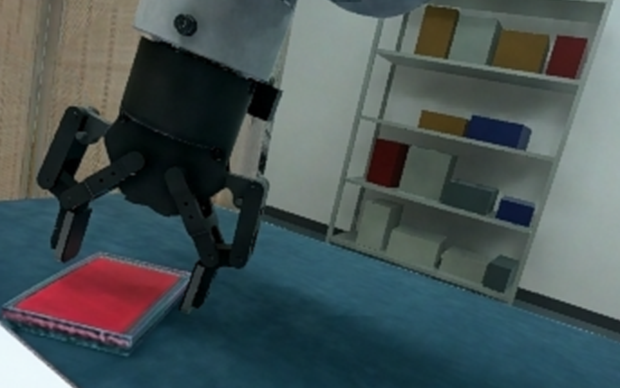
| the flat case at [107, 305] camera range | 323 mm |
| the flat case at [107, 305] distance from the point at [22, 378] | 83 mm |
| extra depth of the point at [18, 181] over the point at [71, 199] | 614 mm |
